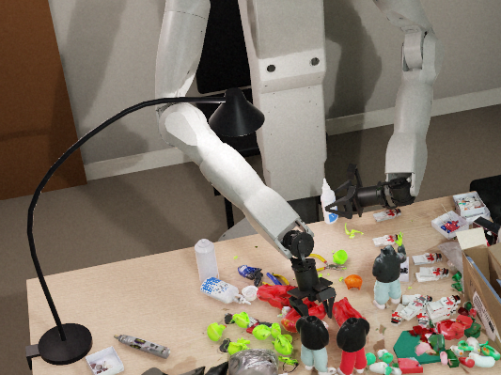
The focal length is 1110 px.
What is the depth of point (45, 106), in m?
4.460
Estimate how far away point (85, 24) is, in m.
4.346
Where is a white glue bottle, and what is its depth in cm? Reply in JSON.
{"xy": [331, 219], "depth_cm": 314.9}
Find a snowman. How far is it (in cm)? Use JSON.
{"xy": [438, 304], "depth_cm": 287.0}
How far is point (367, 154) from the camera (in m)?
4.786
